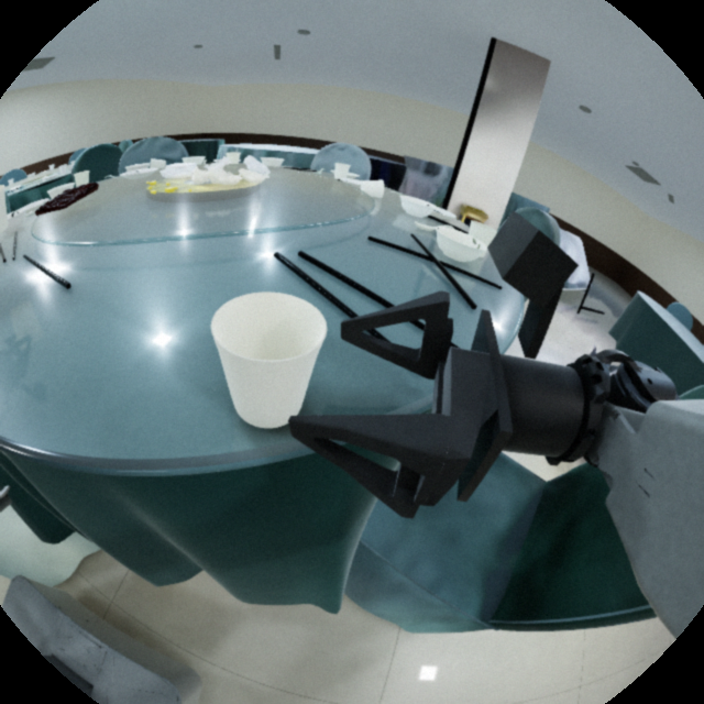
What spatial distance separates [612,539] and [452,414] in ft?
1.432

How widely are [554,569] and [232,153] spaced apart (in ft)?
5.395

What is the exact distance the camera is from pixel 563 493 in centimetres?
45.6

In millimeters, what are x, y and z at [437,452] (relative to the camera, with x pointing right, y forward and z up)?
(31, 101, -36)

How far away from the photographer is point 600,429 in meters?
0.129

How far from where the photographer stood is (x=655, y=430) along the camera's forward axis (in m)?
0.085

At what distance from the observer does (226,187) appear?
0.623 m

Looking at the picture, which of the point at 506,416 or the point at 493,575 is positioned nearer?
the point at 506,416

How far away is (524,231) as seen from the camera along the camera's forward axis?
0.097 m

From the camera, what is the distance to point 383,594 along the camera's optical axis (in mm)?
480

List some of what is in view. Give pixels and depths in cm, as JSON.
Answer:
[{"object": "white bowl", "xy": [463, 252], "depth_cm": 52.9}, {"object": "white cup", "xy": [276, 366], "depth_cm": 14.6}, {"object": "dark red slab", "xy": [57, 201], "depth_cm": 43.5}, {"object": "glass turntable", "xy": [88, 220], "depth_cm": 37.3}]

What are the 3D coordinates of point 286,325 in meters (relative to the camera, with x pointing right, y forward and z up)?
(-0.045, 0.202, 0.019)

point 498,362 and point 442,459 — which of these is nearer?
point 442,459

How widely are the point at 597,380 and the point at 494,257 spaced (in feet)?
0.305

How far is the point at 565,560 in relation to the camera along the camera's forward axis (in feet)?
0.996

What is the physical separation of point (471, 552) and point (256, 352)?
1.625 ft

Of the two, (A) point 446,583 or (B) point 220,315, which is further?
(A) point 446,583

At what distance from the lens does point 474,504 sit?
492mm
